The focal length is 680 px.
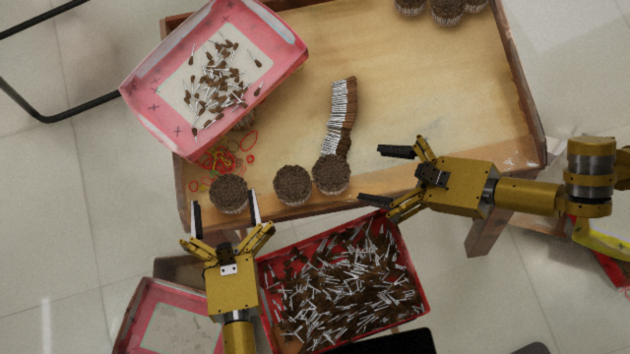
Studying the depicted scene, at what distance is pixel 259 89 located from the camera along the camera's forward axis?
1.342m

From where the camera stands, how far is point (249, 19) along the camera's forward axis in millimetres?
1406

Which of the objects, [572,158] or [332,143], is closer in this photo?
[572,158]

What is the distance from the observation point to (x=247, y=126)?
1.364 metres

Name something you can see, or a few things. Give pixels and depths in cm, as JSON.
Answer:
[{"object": "red box", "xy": [273, 261], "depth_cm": 148.9}, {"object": "pink tray", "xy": [157, 84], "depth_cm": 137.1}]

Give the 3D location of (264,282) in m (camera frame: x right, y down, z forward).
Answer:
(-0.110, 0.229, 1.477)

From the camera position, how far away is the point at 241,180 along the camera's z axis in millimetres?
1288

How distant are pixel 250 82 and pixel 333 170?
0.248m

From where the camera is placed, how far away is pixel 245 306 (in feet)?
3.548

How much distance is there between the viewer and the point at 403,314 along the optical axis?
54.44 inches

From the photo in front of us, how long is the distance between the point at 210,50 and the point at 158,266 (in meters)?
0.840

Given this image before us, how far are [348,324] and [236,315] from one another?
384 mm

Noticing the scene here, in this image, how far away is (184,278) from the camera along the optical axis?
2041 mm

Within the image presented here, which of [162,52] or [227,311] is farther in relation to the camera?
[162,52]

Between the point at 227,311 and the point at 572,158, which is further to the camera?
the point at 227,311

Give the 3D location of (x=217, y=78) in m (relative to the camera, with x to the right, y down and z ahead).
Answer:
(-0.195, -0.197, 1.364)

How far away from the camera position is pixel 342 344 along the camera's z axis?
1.393m

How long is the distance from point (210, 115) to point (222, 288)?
0.385m
